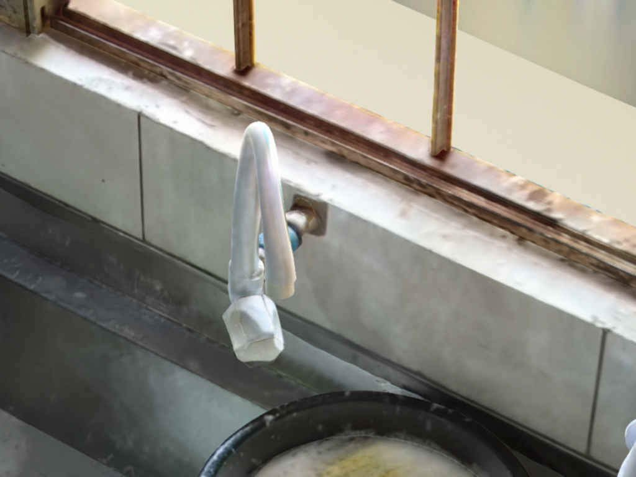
Q: As seen in the photo, which lies farther from the camera: the point at <252, 415> or the point at <265, 236>?
A: the point at <252, 415>
Q: distance camera the white tap knob at <266, 340>
Answer in m.
A: approximately 1.87 m
Q: closer to camera: the point at <87, 385> or the white tap spout at <265, 189>?
A: the white tap spout at <265, 189>
Q: Quick one: depth of the point at <235, 274> in m?
A: approximately 1.90 m
Q: What's the range from the camera to the point at <276, 187> in m?
A: approximately 1.71 m
Q: distance camera the point at <71, 335>
Answer in m.
A: approximately 2.21 m
